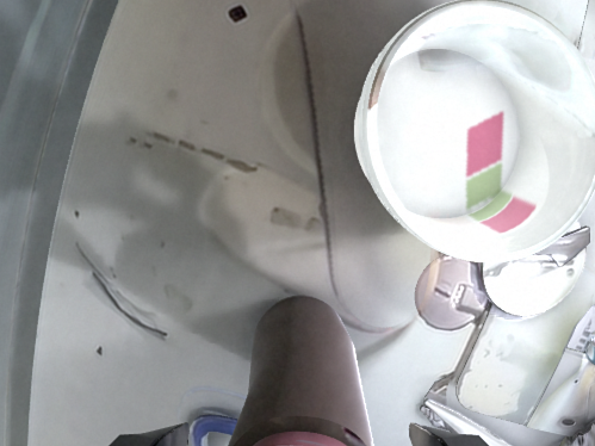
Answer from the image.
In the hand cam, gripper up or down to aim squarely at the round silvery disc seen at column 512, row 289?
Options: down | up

up

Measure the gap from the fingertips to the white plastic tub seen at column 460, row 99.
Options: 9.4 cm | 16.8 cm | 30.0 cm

16.8 cm

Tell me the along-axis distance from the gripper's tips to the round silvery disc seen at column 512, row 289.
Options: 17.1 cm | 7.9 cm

7.9 cm

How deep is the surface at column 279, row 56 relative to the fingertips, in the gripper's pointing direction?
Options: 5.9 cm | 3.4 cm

5.9 cm

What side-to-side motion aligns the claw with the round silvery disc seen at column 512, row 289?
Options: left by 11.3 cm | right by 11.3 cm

right by 11.3 cm

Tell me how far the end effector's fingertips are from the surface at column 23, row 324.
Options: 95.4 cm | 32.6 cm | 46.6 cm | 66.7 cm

32.6 cm

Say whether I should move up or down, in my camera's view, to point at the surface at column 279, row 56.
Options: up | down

up

